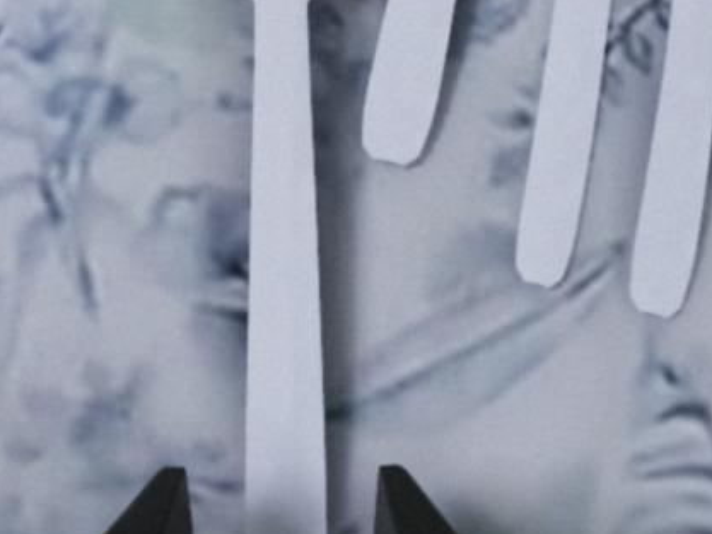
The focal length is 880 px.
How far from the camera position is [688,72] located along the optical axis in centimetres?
14.1

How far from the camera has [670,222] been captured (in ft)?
0.450

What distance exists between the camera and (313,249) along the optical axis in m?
0.128

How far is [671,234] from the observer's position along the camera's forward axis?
137 millimetres

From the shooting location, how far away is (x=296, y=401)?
0.405 feet

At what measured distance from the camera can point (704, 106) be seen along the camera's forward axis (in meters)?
0.140

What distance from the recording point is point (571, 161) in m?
0.141

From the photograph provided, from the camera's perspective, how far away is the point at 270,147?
0.426 feet

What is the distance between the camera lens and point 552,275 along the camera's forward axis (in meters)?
0.136
